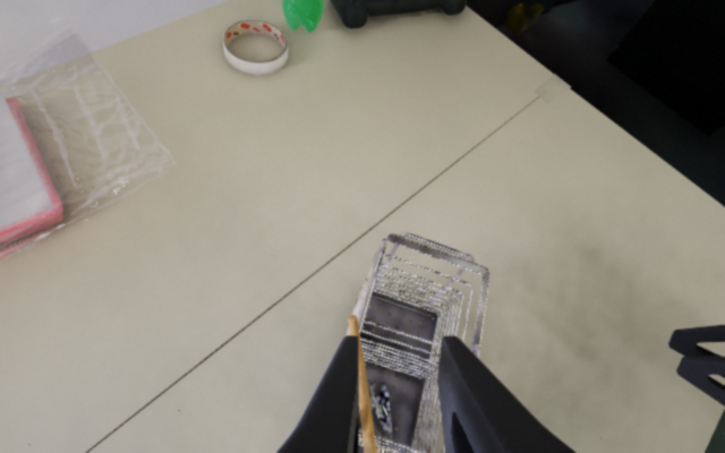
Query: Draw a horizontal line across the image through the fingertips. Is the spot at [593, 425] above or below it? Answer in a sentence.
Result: The spot at [593, 425] appears below the fingertips in the image.
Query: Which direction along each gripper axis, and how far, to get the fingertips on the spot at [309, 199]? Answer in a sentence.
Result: Using the gripper's own axes, the move from the fingertips to the spot at [309, 199] is 68 millimeters to the left, 144 millimeters down and 372 millimeters forward.
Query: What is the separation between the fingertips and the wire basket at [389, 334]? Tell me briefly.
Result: Approximately 323 millimeters.
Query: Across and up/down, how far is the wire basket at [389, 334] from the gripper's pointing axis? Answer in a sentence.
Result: The gripper should go 17 millimeters to the right and 220 millimeters down.
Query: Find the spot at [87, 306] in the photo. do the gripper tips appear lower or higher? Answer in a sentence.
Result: The gripper tips are lower in the photo.
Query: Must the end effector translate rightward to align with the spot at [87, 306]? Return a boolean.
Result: False
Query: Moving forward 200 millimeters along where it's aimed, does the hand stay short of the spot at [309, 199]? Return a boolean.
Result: True
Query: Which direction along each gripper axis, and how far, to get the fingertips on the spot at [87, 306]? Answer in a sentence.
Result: The hand-frame displacement from the fingertips to the spot at [87, 306] is 261 millimeters to the left, 187 millimeters down and 239 millimeters forward.
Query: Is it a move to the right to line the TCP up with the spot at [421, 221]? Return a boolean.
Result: True
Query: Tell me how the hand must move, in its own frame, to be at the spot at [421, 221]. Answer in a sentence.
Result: In the end effector's own frame, reaching the spot at [421, 221] takes a move of 61 millimeters to the right, 171 millimeters down and 371 millimeters forward.
